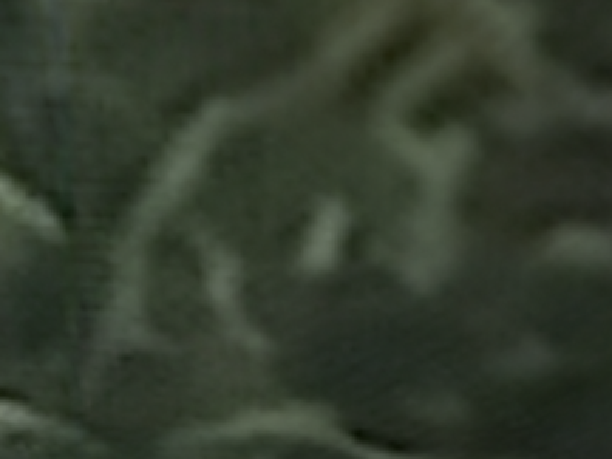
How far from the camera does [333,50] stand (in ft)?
0.207

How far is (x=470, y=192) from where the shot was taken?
0.069 m

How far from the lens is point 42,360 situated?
3.15 inches

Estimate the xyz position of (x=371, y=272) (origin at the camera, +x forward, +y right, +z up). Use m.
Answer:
(0.073, 0.005, -0.003)

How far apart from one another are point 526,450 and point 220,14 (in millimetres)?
44

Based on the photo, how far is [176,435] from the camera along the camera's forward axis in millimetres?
84

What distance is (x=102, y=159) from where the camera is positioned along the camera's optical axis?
69mm

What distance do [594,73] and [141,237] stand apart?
0.106 feet

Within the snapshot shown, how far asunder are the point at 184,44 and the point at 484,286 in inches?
1.07

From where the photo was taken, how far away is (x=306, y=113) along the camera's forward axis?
66 mm

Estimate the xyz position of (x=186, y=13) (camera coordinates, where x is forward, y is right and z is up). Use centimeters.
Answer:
(6.3, -0.7, 1.3)

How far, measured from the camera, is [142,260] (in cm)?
7.4

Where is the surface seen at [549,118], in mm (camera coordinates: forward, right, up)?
(65, 15, 7)

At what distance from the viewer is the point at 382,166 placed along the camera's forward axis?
0.068 metres

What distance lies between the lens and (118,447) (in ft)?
0.281

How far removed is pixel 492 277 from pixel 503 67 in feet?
0.054

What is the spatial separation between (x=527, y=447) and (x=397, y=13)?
3.9 cm

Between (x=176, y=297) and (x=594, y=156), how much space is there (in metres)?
0.031
